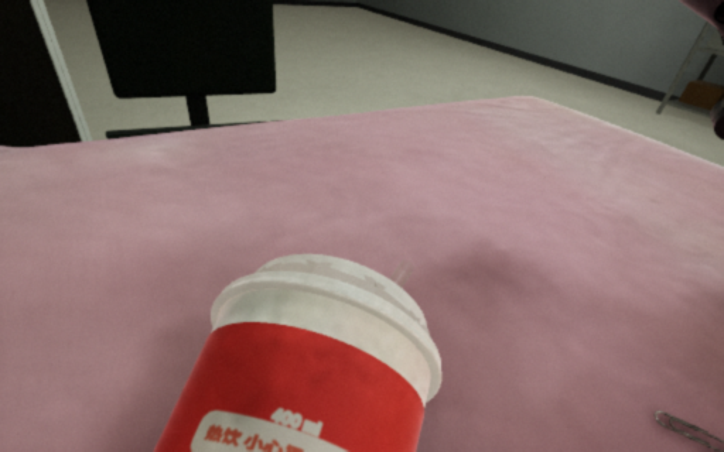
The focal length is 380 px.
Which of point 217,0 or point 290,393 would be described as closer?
point 290,393

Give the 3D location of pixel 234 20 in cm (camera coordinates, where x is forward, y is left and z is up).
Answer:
(92.0, 31.3, 50.3)

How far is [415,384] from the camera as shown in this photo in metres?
0.107

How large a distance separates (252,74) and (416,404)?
105.6 cm

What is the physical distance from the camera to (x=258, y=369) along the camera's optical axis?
93mm

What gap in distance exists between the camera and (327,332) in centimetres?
9.9

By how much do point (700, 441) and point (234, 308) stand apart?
0.658ft

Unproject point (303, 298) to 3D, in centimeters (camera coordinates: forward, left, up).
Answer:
(10.5, 1.6, -2.0)

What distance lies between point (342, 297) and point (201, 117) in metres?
1.065

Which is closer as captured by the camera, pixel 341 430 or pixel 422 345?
pixel 341 430

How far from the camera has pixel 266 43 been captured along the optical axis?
3.205ft

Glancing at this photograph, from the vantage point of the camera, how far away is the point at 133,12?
32.91 inches

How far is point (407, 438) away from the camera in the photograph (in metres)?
0.100

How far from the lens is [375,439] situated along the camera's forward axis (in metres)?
0.090

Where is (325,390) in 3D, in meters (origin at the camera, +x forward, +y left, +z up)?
(0.090, 0.009, -0.039)

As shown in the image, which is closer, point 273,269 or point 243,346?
point 243,346

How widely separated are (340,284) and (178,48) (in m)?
1.017

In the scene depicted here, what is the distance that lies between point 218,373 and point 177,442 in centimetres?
1.7

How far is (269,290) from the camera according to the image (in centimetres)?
11.0

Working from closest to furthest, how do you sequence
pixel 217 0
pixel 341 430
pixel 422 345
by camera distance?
pixel 341 430 → pixel 422 345 → pixel 217 0

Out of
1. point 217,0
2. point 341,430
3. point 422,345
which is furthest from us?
point 217,0

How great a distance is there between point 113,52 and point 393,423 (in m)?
1.061

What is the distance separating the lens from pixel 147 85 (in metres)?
0.927
